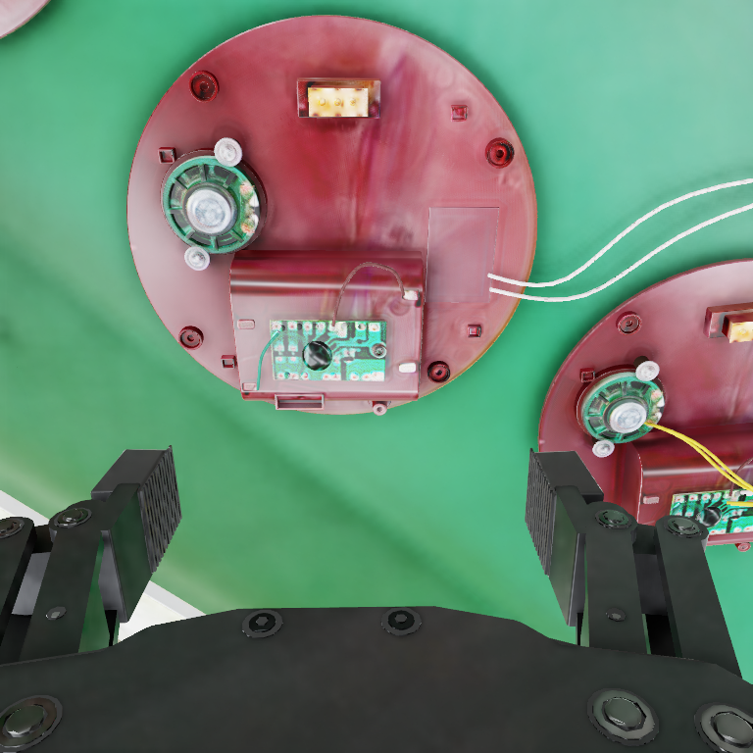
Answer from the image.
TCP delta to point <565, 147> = right by 2.4 in, up by 2.4 in and forward by 3.5 in
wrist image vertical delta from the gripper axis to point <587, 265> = up by 1.0 in
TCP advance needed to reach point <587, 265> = 3.5 in
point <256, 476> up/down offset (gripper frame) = down by 2.4 in
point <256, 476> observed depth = 10.2 in
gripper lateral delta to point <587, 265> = right by 2.8 in
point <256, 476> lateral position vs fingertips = left by 1.7 in
